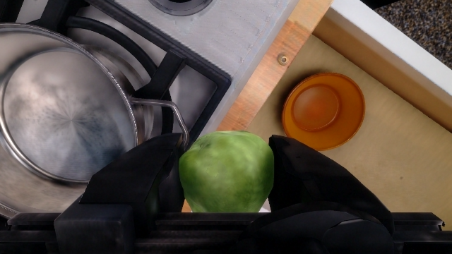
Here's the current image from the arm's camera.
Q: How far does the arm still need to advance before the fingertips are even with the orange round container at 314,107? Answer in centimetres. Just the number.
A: 17.2
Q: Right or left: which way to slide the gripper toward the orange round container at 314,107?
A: right
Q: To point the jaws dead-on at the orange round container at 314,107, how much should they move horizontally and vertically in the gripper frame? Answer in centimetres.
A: right 9.4; down 1.1
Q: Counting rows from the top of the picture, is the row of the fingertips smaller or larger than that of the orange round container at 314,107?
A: larger
